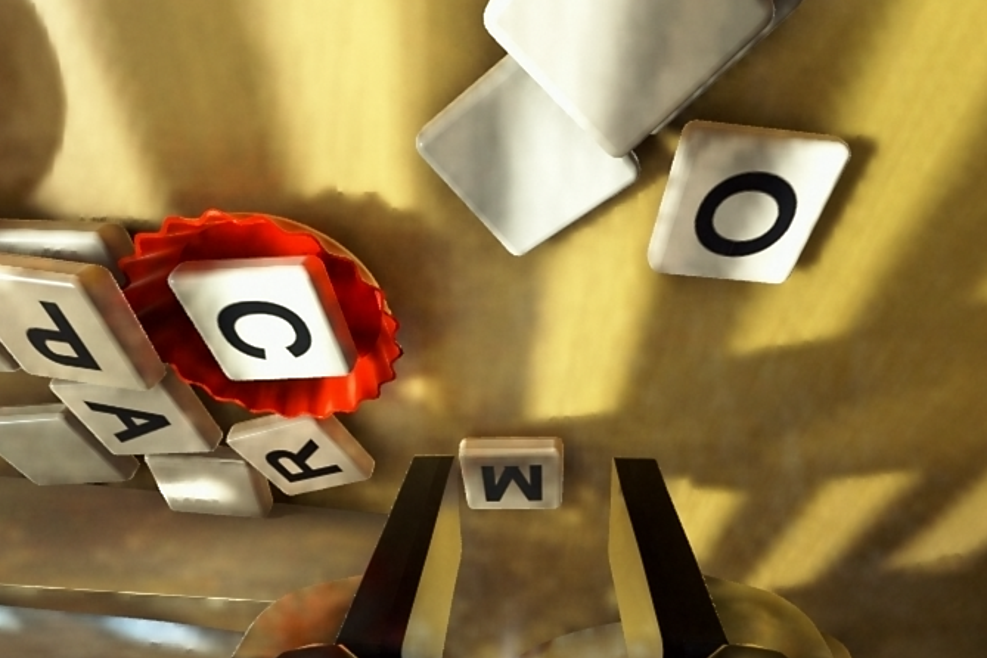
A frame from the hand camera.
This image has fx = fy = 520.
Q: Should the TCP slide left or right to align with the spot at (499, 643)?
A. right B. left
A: B
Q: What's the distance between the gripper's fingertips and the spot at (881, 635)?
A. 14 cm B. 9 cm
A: A
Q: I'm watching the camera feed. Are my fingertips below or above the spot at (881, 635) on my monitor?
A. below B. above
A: B
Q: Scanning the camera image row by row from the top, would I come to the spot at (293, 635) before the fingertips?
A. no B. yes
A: A
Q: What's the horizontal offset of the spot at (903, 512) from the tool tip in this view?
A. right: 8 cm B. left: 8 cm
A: A
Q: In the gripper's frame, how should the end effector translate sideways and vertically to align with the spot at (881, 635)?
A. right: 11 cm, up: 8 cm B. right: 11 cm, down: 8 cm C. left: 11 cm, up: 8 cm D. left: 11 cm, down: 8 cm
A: B
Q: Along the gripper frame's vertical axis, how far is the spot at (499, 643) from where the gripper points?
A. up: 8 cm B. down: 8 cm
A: B
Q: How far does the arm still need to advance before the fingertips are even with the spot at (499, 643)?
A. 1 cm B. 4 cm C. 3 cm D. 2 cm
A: B
